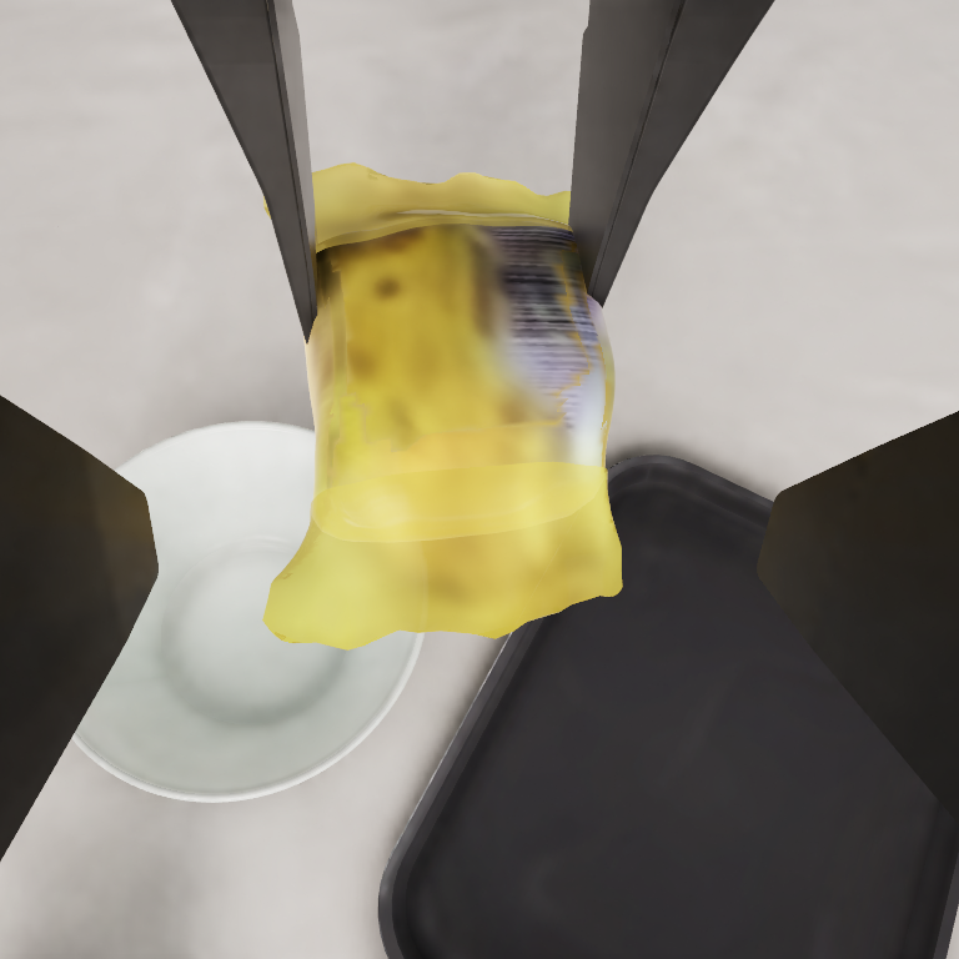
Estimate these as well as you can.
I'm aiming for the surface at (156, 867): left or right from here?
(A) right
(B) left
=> B
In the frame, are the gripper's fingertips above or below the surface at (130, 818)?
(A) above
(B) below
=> A
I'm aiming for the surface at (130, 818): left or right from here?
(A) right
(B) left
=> B
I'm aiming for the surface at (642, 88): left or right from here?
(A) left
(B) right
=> B
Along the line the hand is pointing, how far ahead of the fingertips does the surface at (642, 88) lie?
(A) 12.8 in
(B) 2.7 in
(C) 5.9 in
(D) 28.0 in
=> B
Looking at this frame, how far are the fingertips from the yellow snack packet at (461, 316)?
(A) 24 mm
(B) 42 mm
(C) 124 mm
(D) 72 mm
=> D
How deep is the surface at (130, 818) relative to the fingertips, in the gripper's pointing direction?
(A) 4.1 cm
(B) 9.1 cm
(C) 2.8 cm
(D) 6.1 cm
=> B
